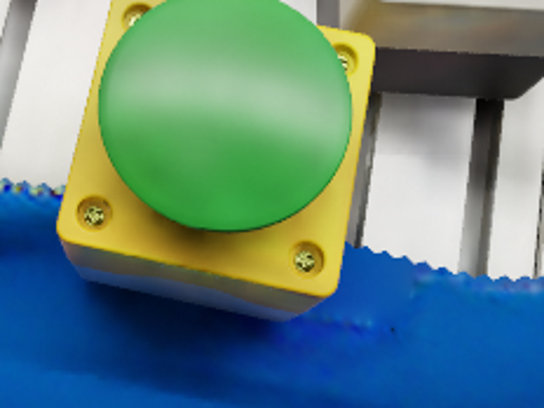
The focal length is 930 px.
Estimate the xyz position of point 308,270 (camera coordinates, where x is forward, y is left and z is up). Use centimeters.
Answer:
(23.5, -0.8, -1.6)

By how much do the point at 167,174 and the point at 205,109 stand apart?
1.7cm

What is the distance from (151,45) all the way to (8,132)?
10.0 cm

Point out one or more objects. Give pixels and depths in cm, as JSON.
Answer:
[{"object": "green button box", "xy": [177, 132], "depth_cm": 20.9}]

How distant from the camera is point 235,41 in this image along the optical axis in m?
0.216

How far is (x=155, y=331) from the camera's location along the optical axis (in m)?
0.286

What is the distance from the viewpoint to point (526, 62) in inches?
11.43

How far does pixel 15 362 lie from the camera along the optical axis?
27.7 centimetres

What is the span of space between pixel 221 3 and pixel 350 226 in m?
0.116

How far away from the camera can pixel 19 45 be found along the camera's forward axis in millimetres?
312

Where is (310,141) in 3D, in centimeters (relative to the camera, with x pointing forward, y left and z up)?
(21.4, -0.8, 1.4)

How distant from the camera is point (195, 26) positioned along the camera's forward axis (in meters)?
0.216

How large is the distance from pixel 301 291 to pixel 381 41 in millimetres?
84

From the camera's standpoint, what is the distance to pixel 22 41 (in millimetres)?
312

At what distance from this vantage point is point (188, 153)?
0.685 ft
